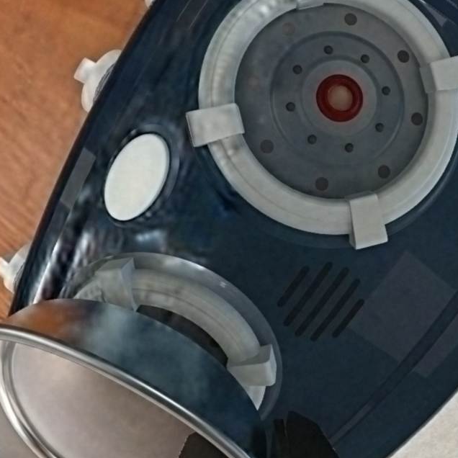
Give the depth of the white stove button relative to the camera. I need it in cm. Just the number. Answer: 11.0
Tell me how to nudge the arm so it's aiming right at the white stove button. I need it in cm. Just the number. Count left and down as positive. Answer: [3.9, -6.4]
